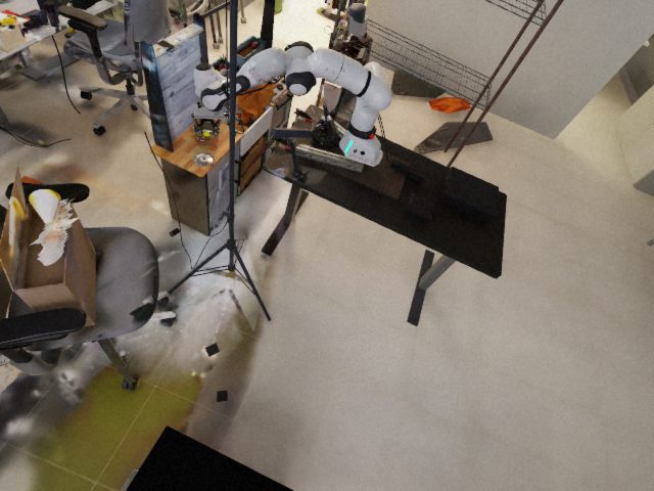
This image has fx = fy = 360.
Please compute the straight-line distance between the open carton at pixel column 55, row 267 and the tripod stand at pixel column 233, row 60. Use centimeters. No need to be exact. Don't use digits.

eighty-three centimetres

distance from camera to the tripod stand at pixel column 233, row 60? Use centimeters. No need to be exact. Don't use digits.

ninety-eight centimetres

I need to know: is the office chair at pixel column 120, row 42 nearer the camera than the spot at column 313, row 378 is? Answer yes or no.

no

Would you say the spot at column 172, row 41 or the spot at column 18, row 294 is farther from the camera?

the spot at column 172, row 41

